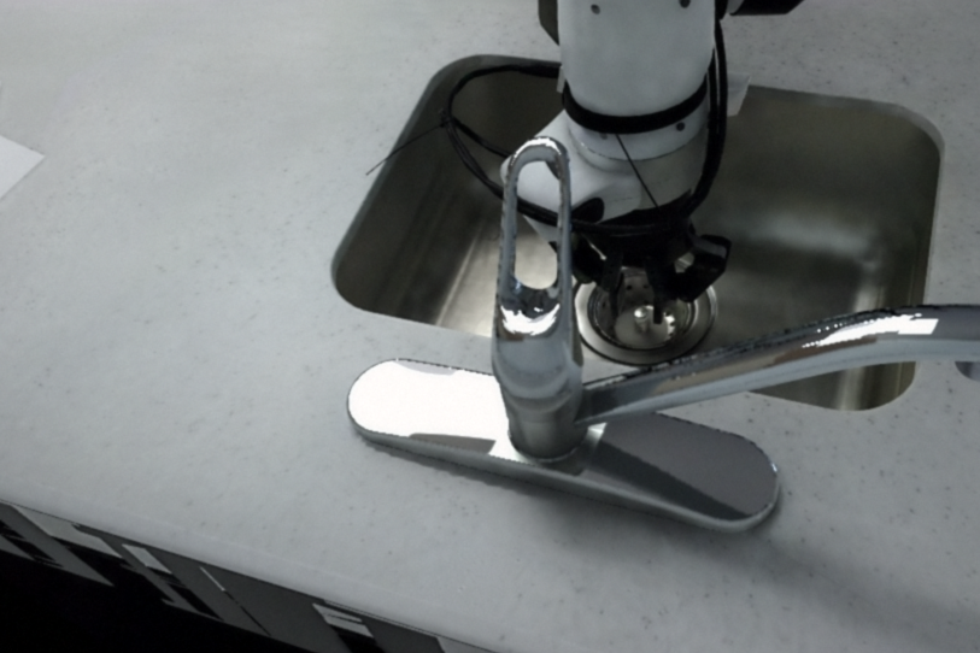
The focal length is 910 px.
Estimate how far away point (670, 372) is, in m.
0.445
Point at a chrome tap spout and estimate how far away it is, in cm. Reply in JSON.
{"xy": [817, 351], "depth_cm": 39.3}
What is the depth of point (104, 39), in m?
0.803
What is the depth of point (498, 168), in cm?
84.4
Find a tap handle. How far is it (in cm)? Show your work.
Location: (521, 339)
Edges: (522, 143), (539, 397)
Span in the image = √((539 - 522)² + (397 - 143)²) = 255 px
Real span ≈ 13.0 cm
Depth = focal length · real span / span in the image = 910 · 13.0 / 255 = 46.4 cm
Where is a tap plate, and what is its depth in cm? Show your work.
Location: (725, 496)
Edges: (351, 385), (777, 495)
Span in the image = √((777 - 351)² + (495 - 385)²) = 440 px
Real span ≈ 25.4 cm
Depth = focal length · real span / span in the image = 910 · 25.4 / 440 = 52.5 cm
